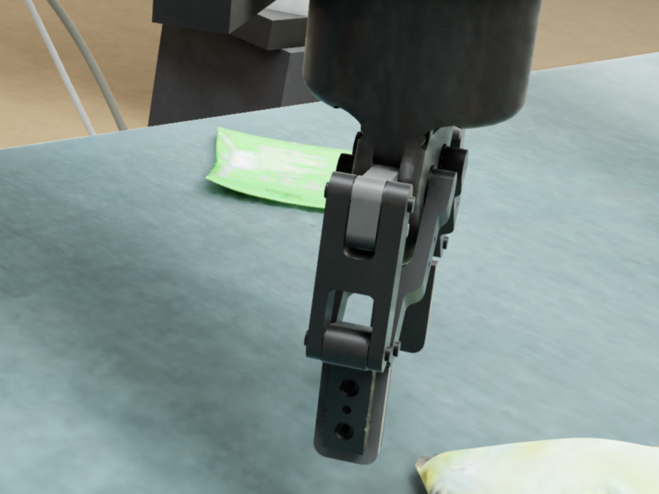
the green sachet packet at 238,158 camera depth = 83 cm.
depth offset the point at 46,169 relative to the point at 133,327 = 15 cm.
the point at 651,254 camera range = 83 cm.
measured depth of the point at 325,380 = 48 cm.
the point at 183,63 depth value = 116 cm.
the point at 257,239 observed depth = 74 cm.
